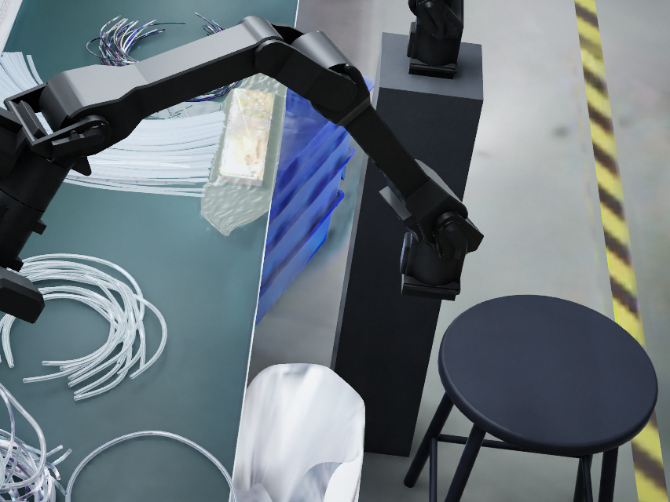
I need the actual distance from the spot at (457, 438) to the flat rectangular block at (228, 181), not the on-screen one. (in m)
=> 0.70 meters
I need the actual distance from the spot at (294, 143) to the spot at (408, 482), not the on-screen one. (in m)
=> 0.61 meters
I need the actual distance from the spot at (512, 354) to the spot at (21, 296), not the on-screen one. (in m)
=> 0.95 meters
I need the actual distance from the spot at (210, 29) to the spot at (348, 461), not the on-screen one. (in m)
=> 0.69 meters
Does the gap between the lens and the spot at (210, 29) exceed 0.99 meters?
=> Yes
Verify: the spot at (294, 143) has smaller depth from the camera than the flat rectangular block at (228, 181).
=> No
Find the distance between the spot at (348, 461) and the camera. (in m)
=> 1.80 meters
